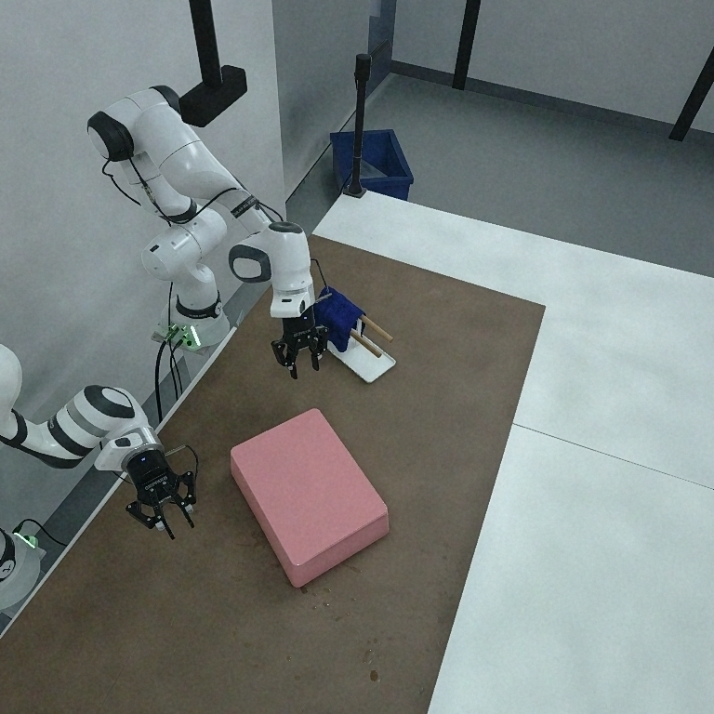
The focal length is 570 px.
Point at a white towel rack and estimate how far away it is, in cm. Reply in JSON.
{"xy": [373, 359], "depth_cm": 155.9}
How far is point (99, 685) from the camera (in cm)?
104.4
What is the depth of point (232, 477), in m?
1.320
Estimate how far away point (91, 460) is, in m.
2.134
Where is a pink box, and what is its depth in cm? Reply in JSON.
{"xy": [325, 488], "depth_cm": 120.3}
